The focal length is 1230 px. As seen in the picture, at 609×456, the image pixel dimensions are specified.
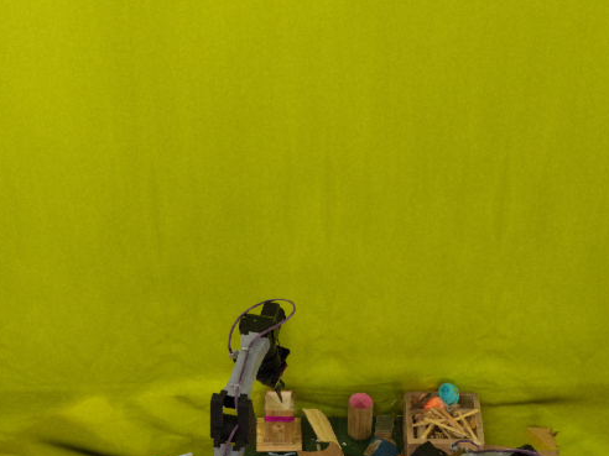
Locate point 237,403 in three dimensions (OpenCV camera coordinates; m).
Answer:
(-0.150, 0.392, 2.743)

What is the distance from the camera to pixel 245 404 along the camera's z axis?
273.1 centimetres

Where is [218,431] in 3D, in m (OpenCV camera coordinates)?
(-0.194, 0.460, 2.773)

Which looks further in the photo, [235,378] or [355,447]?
[355,447]

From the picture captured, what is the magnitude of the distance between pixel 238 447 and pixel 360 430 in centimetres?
51.9

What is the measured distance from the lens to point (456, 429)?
122.64 inches

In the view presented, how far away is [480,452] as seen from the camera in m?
2.717

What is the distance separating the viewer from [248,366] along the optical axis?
280.1 cm

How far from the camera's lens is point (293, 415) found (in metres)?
3.141

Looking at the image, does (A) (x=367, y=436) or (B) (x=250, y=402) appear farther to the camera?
(A) (x=367, y=436)

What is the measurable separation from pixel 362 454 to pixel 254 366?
51.9cm

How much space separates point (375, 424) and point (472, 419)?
0.264 meters

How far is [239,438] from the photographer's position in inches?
108.72

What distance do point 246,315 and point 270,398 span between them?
0.395 m

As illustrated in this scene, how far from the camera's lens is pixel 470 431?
3097 mm

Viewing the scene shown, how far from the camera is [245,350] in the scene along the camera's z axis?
9.277 ft
